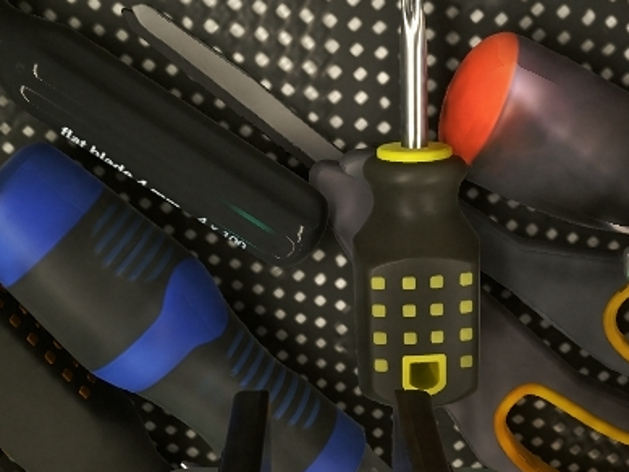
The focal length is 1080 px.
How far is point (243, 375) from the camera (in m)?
0.262
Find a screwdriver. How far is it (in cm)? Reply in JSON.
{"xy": [613, 175], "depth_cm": 24.0}
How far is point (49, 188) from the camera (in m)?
0.241
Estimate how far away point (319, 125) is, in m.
0.265
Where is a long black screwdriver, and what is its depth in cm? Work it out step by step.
Location: (33, 44)
Edge pixels: (84, 148), (134, 68)
Apparent size = √((134 - 84)² + (148 - 68)²) = 94 px
Physical size ≈ 2.2 cm
Distance from the camera = focal length · physical size / apparent size = 1080 · 2.2 / 94 = 25.3 cm
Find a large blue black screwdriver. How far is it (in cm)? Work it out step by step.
Location: (52, 231)
Edge pixels: (145, 397), (226, 301)
Apparent size = √((226 - 145)² + (397 - 301)²) = 126 px
Physical size ≈ 3.0 cm
Distance from the camera = focal length · physical size / apparent size = 1080 · 3.0 / 126 = 25.7 cm
